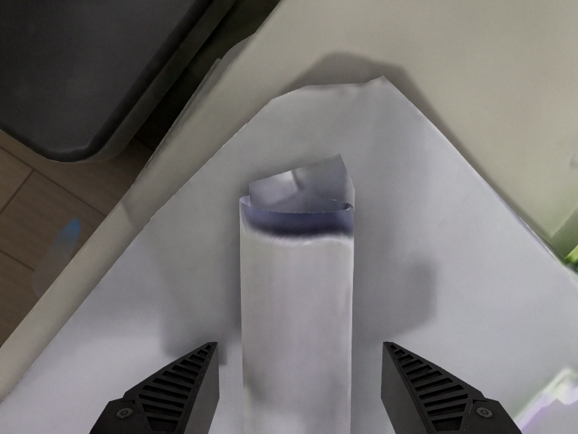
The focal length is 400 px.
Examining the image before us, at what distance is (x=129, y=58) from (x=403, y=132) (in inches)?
21.81

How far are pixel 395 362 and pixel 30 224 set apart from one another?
962 millimetres

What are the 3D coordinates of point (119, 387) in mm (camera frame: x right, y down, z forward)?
(-80, 81, 189)

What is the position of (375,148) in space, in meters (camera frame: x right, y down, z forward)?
(0.042, -0.033, 0.192)

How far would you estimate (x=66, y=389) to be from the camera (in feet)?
0.602

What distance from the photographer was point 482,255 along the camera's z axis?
21.3 centimetres

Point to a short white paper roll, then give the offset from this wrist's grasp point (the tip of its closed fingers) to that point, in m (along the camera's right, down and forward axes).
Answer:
(276, 370), offset (-0.010, -0.007, -0.032)

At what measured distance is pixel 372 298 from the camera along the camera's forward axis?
0.686 ft

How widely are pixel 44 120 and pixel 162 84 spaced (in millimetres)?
209

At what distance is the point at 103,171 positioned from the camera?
91.4 cm

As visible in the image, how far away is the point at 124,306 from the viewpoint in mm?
184

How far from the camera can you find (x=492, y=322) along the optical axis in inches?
8.77

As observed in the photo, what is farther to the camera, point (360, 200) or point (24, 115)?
point (24, 115)

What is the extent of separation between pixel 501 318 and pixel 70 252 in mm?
936

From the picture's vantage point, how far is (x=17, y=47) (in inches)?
22.63

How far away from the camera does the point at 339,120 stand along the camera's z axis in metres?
0.188

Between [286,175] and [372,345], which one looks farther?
[372,345]

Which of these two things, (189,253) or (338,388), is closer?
(338,388)
